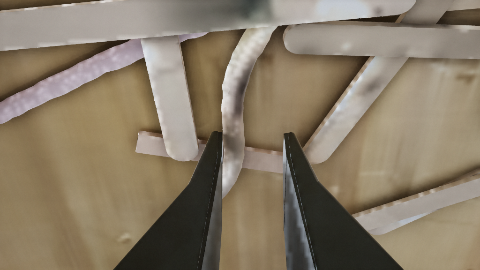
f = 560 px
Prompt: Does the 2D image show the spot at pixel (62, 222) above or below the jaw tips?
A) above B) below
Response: B)

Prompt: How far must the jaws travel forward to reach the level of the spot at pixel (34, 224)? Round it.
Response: 1 inch

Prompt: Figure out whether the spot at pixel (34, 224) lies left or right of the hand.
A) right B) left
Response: B)

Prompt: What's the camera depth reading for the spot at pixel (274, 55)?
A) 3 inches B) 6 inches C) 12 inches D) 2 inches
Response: B)

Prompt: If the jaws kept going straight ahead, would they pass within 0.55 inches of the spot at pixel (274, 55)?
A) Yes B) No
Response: B)

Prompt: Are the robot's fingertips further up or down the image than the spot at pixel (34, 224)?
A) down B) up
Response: B)

